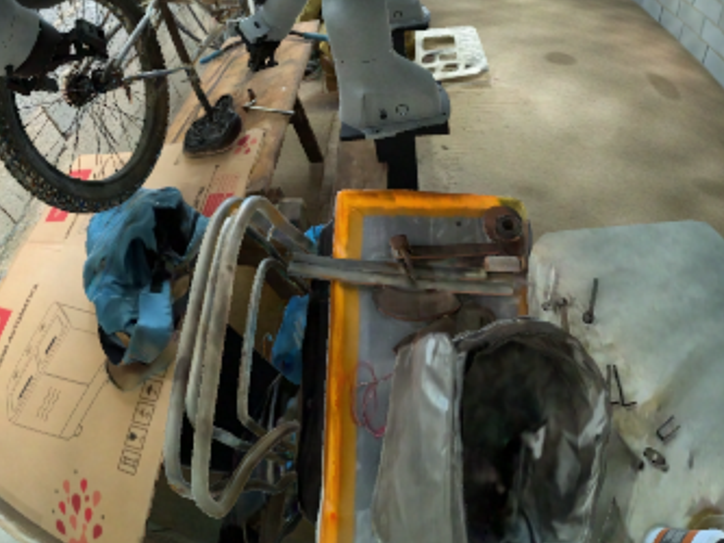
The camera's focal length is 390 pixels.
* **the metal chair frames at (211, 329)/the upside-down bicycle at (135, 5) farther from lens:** The upside-down bicycle.
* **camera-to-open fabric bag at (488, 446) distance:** 580 mm.
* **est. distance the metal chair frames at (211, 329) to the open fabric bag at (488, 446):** 464 mm.
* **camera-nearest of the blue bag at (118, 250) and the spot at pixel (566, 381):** The spot at pixel (566, 381).
